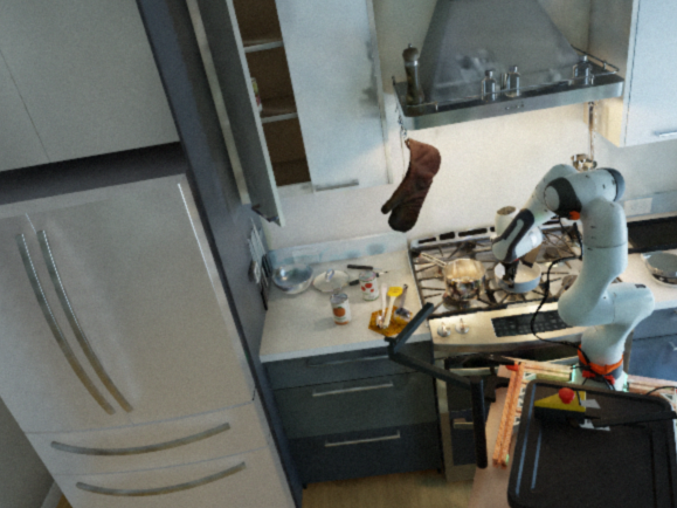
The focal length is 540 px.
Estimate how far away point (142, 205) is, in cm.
159.5
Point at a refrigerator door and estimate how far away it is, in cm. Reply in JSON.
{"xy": [147, 297], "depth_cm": 174.5}
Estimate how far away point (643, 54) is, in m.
1.908
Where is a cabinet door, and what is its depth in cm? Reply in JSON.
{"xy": [237, 97], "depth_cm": 183.5}
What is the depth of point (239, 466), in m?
2.128
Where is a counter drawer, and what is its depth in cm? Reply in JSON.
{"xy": [375, 407], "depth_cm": 232.5}
